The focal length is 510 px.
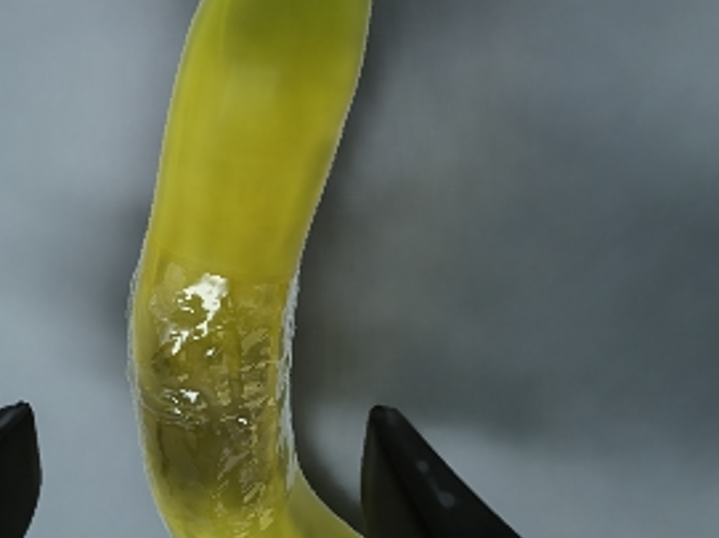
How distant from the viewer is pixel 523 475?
5.73 inches

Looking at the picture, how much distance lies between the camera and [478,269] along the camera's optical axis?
12.4 centimetres

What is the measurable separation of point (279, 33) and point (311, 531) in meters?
0.11

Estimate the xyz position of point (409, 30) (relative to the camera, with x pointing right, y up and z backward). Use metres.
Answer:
(0.009, 0.048, -0.105)

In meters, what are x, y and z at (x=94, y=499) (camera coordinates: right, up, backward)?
(-0.090, -0.077, -0.160)

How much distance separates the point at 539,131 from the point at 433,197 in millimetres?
24

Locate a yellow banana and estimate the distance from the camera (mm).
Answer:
(274, 17), 73 mm

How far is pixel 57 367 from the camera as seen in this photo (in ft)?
0.46

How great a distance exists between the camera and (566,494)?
14.7cm

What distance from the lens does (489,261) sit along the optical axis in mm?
124

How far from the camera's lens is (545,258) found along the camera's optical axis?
12.3 cm

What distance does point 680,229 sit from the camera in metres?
0.12

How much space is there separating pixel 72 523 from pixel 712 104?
0.21m

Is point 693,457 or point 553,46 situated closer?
point 553,46

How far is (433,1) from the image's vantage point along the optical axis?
0.10 meters

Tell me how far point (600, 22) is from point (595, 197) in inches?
1.33

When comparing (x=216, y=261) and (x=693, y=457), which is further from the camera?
(x=693, y=457)

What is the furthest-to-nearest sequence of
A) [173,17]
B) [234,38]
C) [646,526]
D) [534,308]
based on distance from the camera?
1. [646,526]
2. [534,308]
3. [173,17]
4. [234,38]
